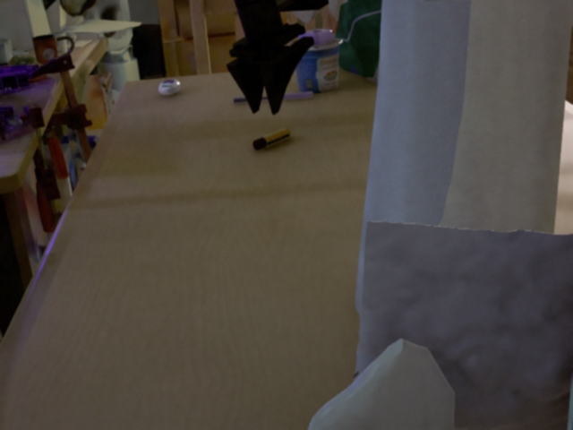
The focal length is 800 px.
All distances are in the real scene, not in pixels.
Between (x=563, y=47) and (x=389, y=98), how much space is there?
4.94 inches

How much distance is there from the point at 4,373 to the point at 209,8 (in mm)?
1533

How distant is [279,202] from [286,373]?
362 mm

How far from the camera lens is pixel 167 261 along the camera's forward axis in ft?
2.784

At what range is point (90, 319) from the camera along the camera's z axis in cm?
74.7

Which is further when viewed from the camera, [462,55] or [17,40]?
[17,40]

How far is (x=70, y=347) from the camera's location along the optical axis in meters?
0.704

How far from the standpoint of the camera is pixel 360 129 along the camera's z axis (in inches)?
47.98

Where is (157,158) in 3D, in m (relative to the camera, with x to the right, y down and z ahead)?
(-0.188, -0.083, 1.166)

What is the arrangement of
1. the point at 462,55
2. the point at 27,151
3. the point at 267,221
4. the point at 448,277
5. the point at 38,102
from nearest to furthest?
the point at 448,277
the point at 462,55
the point at 267,221
the point at 27,151
the point at 38,102

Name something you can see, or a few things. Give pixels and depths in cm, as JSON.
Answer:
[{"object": "reddish-brown mug", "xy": [45, 55], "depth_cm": 199.1}]

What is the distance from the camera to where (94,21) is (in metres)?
2.470

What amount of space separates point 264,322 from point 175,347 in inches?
3.25

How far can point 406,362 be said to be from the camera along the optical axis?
0.441m

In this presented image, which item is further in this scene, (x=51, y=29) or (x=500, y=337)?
(x=51, y=29)

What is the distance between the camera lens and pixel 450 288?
48.2 centimetres

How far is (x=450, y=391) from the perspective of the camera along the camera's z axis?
0.454 meters

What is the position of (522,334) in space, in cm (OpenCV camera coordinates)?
(14.6, 7.4, 49.6)
